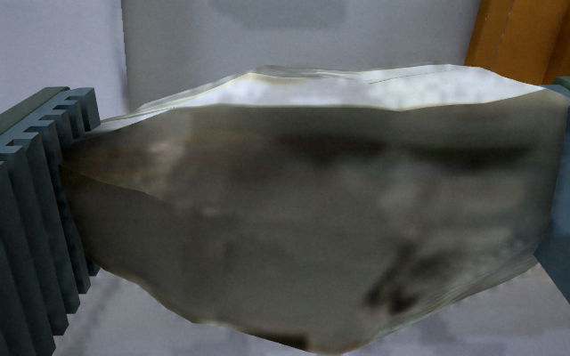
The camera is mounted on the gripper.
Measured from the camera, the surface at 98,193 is 6.4 cm away.
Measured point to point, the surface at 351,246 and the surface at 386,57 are 15.2 cm apart.
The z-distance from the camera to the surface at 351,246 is 7.1 cm.
